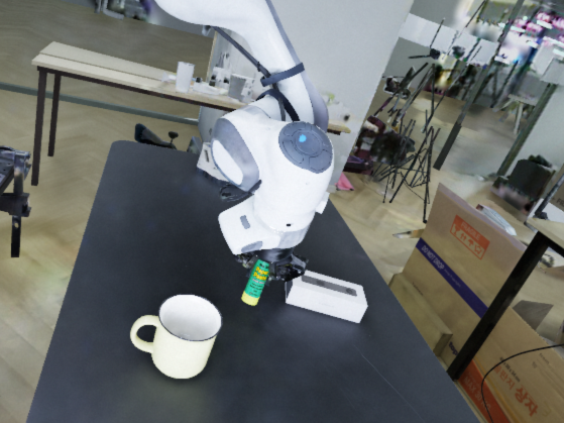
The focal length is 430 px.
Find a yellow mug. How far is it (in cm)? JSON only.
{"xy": [199, 321], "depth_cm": 67.6}
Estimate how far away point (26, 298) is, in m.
1.625
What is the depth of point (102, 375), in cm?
59.9
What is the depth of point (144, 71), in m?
2.369
